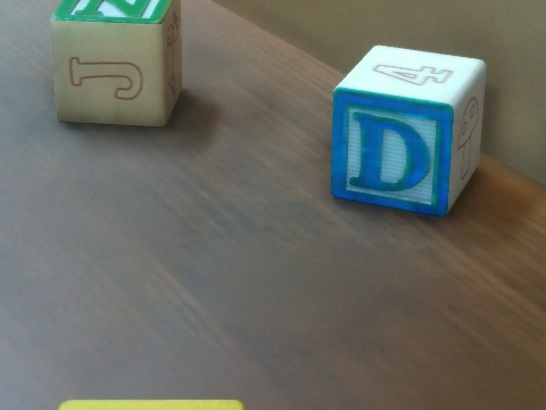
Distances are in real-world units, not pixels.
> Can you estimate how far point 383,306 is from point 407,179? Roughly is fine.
5 cm.
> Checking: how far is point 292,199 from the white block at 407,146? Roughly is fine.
3 cm.
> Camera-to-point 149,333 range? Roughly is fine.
32 cm.
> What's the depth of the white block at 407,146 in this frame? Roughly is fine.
36 cm.
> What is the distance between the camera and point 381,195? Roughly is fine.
37 cm.
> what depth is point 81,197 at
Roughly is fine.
37 cm.
